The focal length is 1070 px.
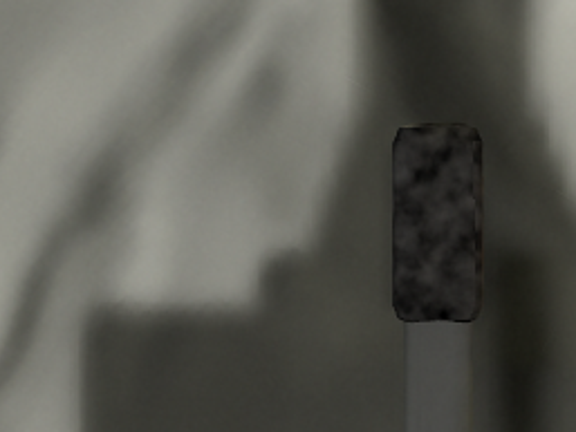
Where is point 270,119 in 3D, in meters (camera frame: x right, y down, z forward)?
(-0.003, -0.014, 0.161)

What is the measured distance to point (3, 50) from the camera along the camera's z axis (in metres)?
0.165

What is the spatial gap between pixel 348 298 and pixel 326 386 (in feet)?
0.043

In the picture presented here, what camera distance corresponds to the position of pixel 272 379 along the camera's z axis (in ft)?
0.524

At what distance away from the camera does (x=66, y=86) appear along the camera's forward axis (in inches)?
6.46

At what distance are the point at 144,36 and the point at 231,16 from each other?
13 mm

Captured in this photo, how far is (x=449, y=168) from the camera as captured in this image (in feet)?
0.339

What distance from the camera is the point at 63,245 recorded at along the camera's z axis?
163 millimetres

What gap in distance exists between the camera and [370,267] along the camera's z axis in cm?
15.9

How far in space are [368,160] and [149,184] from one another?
0.033 meters

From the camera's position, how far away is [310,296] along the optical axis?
0.159 m

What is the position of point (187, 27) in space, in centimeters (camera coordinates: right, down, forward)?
(-1.5, -2.8, 16.3)

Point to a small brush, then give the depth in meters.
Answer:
(433,316), 0.103 meters

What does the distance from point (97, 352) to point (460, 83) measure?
0.220 ft

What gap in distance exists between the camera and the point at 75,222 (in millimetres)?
163
